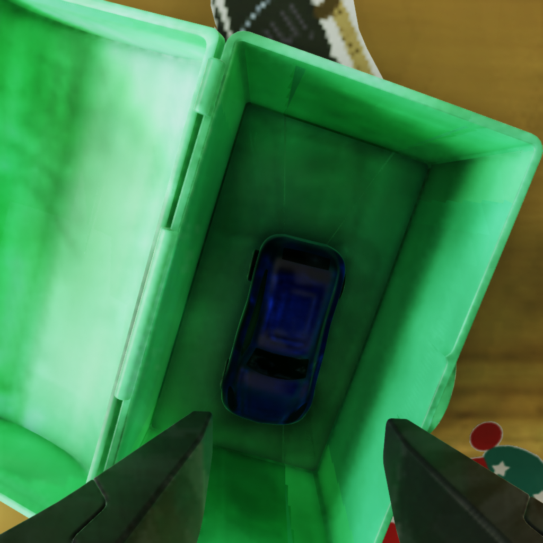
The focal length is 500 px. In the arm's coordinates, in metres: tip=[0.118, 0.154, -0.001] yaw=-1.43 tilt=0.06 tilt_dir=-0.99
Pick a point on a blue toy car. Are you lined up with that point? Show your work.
Blue toy car: pixel (290, 362)
Spot straight below the gripper: (281, 346)
Gap right in the image ≈ 0.003 m
Gap up in the image ≈ -0.006 m
Image right, in the arm's axes = (cos(yaw), sin(yaw)) = (cos(-1.43), sin(-1.43)) = (0.140, -0.990)
Image up, in the arm's axes = (-sin(yaw), cos(yaw)) = (0.990, 0.140)
Move = gap right × image right + gap up × image up = 0.003 × (0.140, -0.990) + (-0.006) × (0.990, 0.140) = (-0.006, -0.004) m
Goal = tip + move = (0.118, 0.154) + (-0.006, -0.004) = (0.112, 0.150) m
Distance to move = √((-0.006)² + (-0.004)²) = 0.007 m
Lined up (within 0.02 m)? 0.007 < 0.02, so yes
